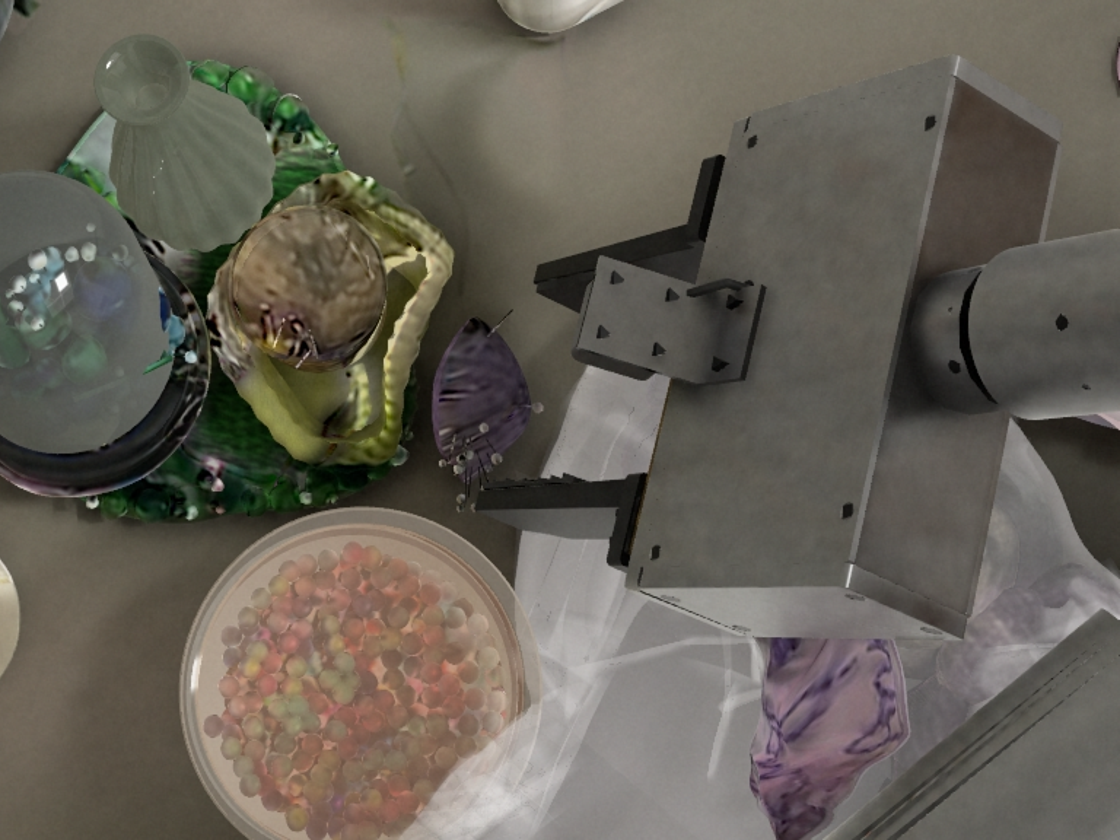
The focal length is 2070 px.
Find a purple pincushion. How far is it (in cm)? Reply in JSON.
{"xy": [476, 387], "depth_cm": 67.1}
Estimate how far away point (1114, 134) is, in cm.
71.1
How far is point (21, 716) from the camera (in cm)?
70.7
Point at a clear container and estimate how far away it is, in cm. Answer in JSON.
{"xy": [91, 470], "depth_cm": 68.9}
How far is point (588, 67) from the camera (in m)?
0.733
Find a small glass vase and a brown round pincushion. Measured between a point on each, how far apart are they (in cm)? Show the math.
Small glass vase: at (171, 134), depth ≈ 64.2 cm
Brown round pincushion: at (330, 276), depth ≈ 67.0 cm
Gap across the image ≈ 6.4 cm
Depth gap = 67.0 − 64.2 = 2.8 cm
Total distance = √(gap across the image² + depth gap²) = √(6.4² + 2.8²) = 7.0 cm
